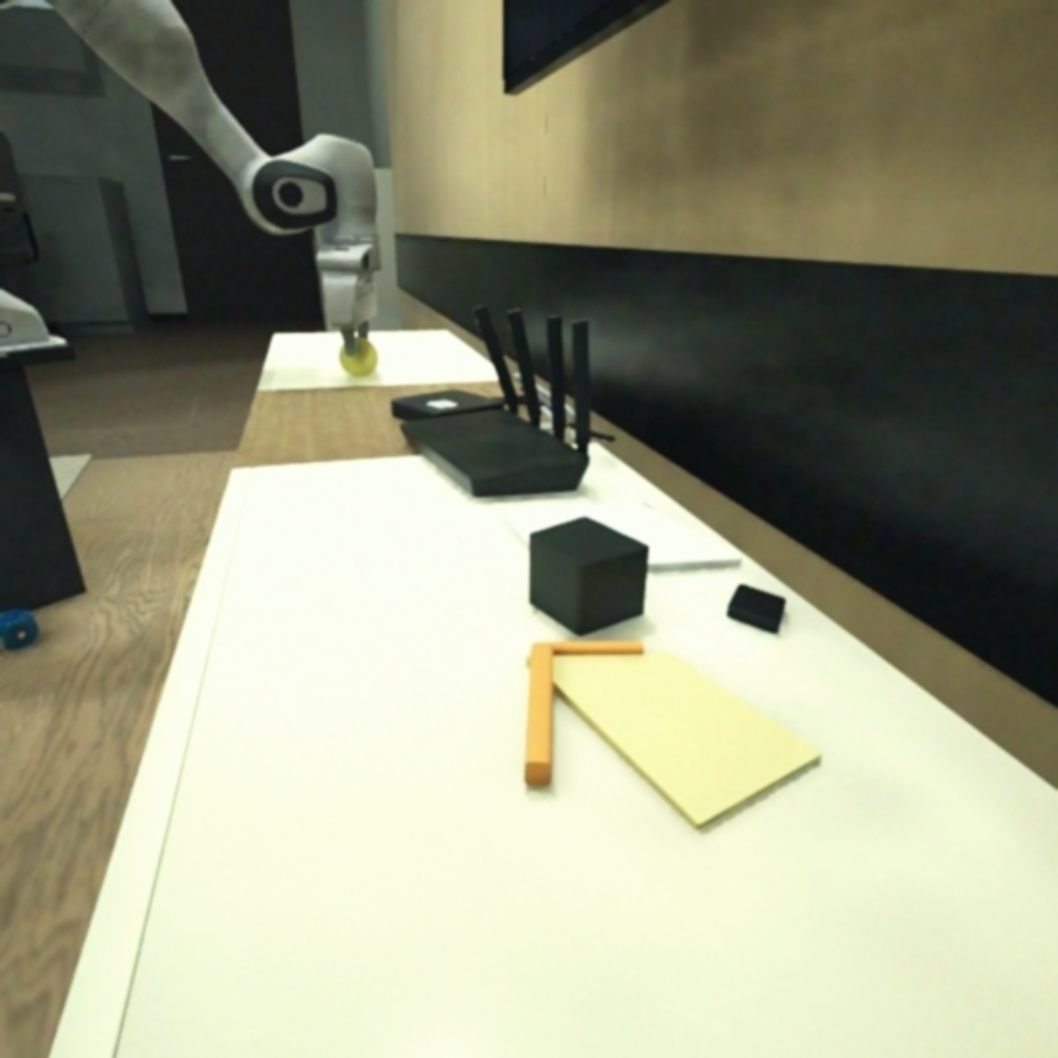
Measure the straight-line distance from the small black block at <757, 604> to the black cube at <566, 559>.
13.2 cm
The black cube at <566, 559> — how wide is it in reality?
7.4 cm
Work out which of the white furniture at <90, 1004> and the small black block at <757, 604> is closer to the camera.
The white furniture
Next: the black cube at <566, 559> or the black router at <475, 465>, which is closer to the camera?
The black cube
